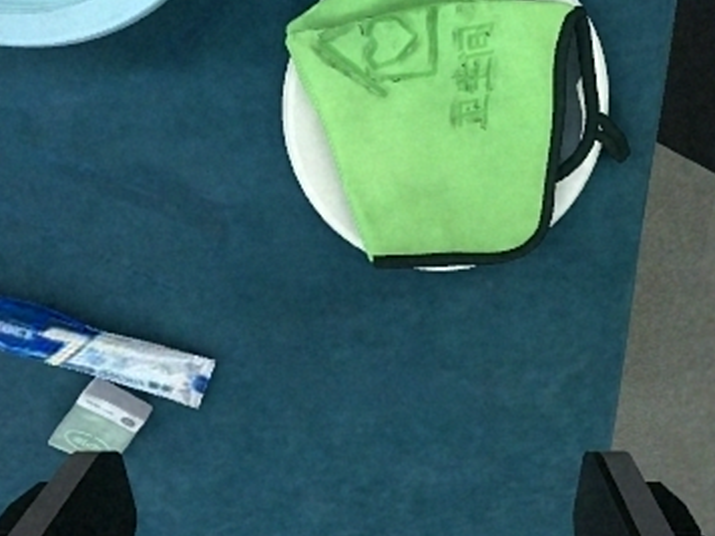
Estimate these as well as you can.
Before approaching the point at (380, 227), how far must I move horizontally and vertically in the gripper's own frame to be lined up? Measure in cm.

Aligning the claw with the point at (380, 227) in the gripper's own frame takes 0.3 centimetres left and 4.5 centimetres down.

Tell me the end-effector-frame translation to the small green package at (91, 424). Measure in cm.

It's 24.4 centimetres left, 21.9 centimetres down and 28.2 centimetres forward in the gripper's frame.

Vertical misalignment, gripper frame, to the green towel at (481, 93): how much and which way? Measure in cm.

Approximately 4.2 centimetres up.

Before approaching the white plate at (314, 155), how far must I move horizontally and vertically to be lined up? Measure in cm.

Translate 4.7 centimetres left and 0.2 centimetres up.

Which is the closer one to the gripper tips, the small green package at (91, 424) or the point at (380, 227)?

That would be the point at (380, 227).

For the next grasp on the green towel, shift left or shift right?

Confirmed: right.

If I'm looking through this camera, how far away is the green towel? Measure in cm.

It's roughly 34.0 centimetres from the lens.

